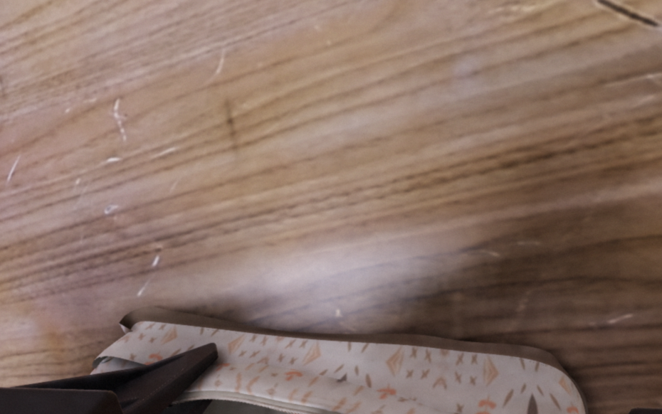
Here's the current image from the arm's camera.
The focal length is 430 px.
In this picture, how far from the camera is point 487,121?

around 16.2 cm

In this picture, how far from the camera is point 502,7?

around 15.9 cm

point 458,94 further than 20 cm from cam
Answer yes or no.

no

What depth does the camera see point 403,107 at?

around 17.2 cm

Which is closer to where the photo was taken from, point 24,233 or point 215,154?

point 215,154

